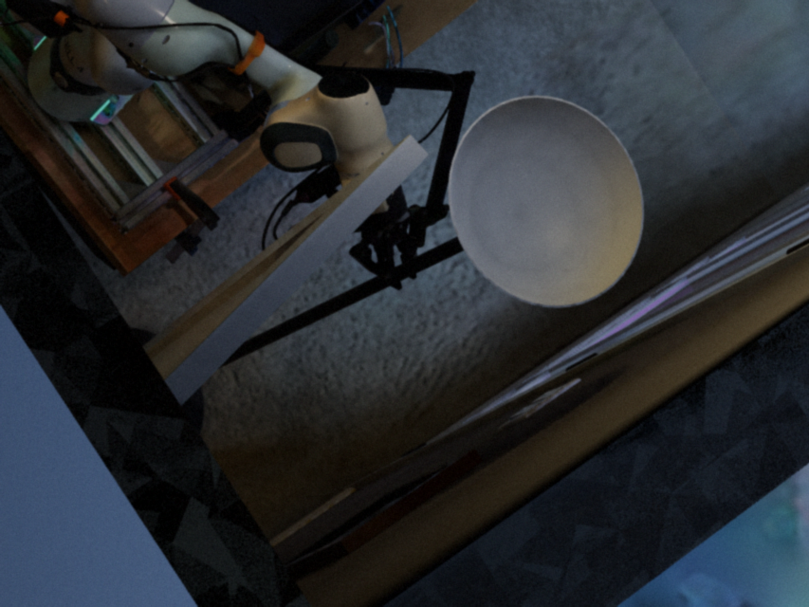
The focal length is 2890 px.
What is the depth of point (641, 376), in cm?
370.0
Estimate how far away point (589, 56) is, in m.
5.979
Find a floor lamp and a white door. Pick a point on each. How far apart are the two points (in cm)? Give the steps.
Floor lamp: at (536, 178), depth ~ 387.0 cm
White door: at (187, 344), depth ~ 373.7 cm
Gap across the image ~ 50.3 cm
Depth gap = 387.0 - 373.7 = 13.3 cm
Straight-line distance = sqrt(gap across the image**2 + depth gap**2) = sqrt(50.3**2 + 13.3**2) = 52.0 cm
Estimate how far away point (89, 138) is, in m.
4.705
